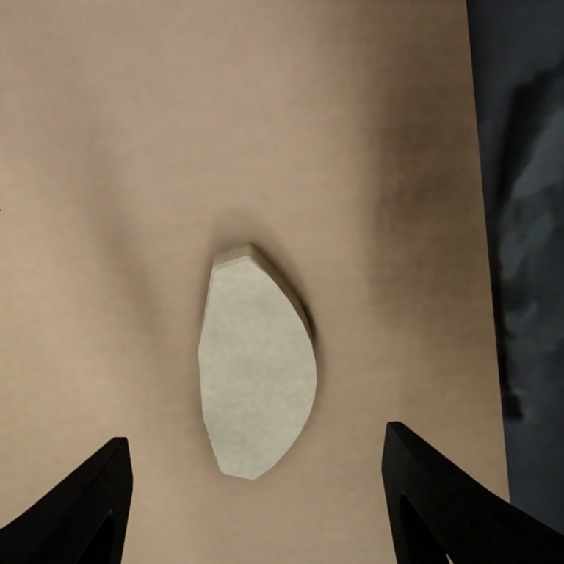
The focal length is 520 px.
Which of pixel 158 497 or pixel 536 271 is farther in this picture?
pixel 158 497

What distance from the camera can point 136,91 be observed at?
116 millimetres

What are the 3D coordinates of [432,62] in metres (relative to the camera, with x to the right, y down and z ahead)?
(0.033, -0.049, 0.115)

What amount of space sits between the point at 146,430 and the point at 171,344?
3.2cm

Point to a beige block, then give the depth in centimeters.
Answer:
[278,382], 13.8 centimeters

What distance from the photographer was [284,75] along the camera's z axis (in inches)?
4.55

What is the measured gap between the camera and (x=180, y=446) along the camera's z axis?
161 millimetres

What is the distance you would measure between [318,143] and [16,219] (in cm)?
7.6

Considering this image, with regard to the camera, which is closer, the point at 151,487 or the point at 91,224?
the point at 91,224

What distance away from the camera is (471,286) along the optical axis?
0.140 metres

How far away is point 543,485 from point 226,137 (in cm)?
15.7

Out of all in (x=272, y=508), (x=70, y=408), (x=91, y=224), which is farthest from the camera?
(x=272, y=508)

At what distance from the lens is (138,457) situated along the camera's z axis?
0.162 meters

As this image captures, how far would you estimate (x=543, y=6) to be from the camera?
115mm

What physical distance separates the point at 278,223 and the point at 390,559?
0.435 ft

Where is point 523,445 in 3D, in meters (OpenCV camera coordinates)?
(0.079, 0.053, 0.171)

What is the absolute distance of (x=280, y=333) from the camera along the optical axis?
0.432 feet

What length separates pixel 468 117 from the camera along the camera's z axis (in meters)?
0.121
